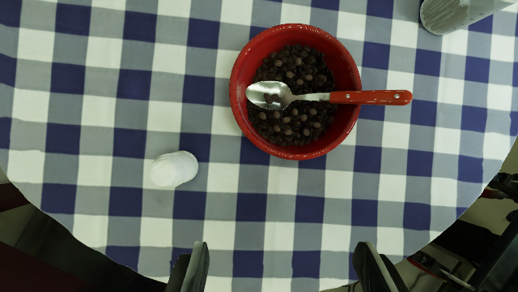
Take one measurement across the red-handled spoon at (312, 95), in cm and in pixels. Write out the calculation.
True size ≈ 19.4 cm
Edge pixels: (246, 95), (412, 95)
Apparent size = 412 - 246 = 166 px
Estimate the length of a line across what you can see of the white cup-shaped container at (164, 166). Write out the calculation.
True size ≈ 3.8 cm
Edge pixels: (166, 154), (179, 184)
Apparent size = √((179 - 166)² + (184 - 154)²) = 33 px
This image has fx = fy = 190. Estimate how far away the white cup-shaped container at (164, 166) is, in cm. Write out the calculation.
Distance = focal length · true size / apparent size = 190 · 3.8 / 33 = 21.9 cm
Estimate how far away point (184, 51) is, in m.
0.28
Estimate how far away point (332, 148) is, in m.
0.24
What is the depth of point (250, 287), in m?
0.28
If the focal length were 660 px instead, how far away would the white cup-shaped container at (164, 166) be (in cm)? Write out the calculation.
Distance = focal length · true size / apparent size = 660 · 3.8 / 33 = 76.0 cm
